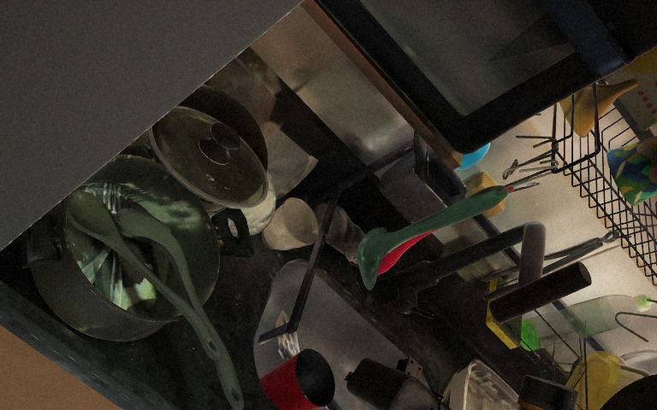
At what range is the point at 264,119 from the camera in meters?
1.102

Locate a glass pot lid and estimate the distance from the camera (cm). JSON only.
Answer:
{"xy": [187, 148], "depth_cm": 88.4}

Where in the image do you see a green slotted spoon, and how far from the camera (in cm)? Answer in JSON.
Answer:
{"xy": [389, 241], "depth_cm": 91.3}

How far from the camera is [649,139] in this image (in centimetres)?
92.3

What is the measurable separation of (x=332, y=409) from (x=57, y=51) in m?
1.020

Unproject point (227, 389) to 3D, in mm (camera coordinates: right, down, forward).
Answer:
(-107, 194, 736)

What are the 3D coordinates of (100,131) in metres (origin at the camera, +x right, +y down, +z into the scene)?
(-0.112, -0.036, 0.342)

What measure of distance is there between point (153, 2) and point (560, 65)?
1.553 feet

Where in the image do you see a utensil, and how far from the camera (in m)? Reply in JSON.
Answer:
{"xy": [116, 272], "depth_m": 0.811}

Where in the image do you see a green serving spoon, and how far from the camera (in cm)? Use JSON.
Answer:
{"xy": [90, 212], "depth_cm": 81.5}

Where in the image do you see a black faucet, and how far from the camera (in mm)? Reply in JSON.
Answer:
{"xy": [508, 309], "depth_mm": 913}

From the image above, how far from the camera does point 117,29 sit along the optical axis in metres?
0.302

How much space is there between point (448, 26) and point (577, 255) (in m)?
0.573

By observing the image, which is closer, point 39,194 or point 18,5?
point 18,5

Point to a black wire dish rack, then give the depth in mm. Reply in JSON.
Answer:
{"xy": [635, 129], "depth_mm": 971}

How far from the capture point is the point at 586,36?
1.939ft

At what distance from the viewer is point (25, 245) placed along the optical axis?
2.198 ft

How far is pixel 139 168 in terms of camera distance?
837 millimetres

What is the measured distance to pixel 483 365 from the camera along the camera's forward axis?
4.244 feet

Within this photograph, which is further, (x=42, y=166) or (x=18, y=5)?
(x=42, y=166)

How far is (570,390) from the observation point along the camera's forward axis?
0.625 metres

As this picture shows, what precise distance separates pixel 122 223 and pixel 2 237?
41.0cm

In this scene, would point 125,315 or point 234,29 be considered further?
point 125,315
